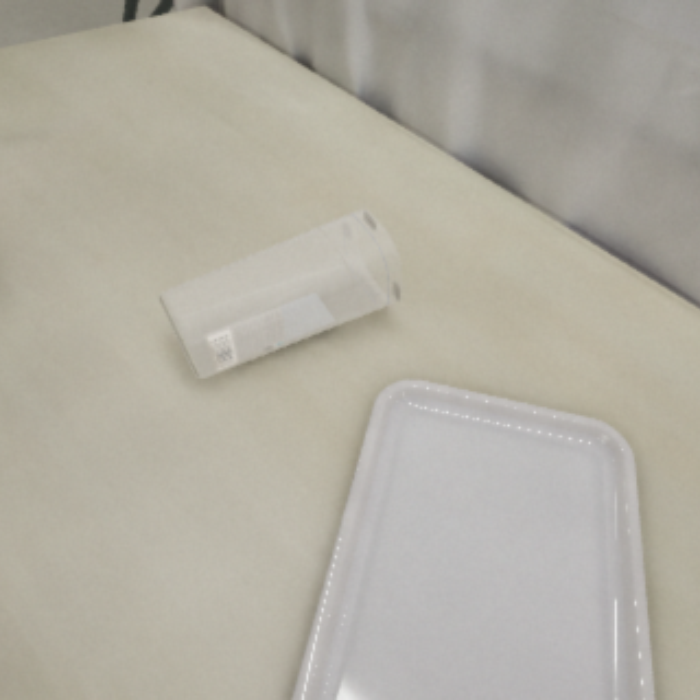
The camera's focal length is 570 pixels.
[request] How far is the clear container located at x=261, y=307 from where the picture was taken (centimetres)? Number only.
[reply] 40.0
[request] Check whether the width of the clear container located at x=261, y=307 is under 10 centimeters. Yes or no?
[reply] Yes
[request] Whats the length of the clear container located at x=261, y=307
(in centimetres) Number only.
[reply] 16.7
